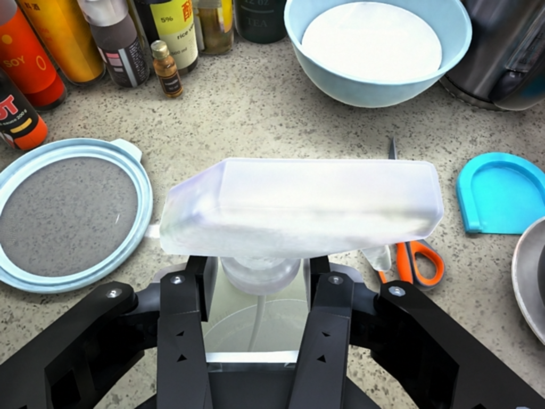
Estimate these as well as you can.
What's the spatial distance between the point at <145, 109> and the round lid at <92, 189>? Answer in cm. Answer in JSON.
Answer: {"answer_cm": 13.1}
What depth does the camera see the small brown bottle at <174, 88> at? Answer in cm. Answer in JSON.
Answer: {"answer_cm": 52.3}
Which of the point at <318, 255> and the round lid at <92, 189> is the camera farther from? Answer in JSON.
Answer: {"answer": "round lid at <92, 189>"}
Quick one: depth of the point at <21, 44>? Answer in cm. Answer in JSON.
Answer: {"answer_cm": 43.9}
Is the point at <424, 168> more remote from the camera than the blue bowl at <439, 17>? Answer in JSON.
Answer: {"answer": false}
Please report the distance between the lens and the point at <355, 6>. Answer in cm. Answer in JSON.
Answer: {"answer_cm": 55.1}
What's the distance to the point at <219, 87> from the camera position? Answer in cm. Answer in JSON.
Answer: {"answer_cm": 54.8}
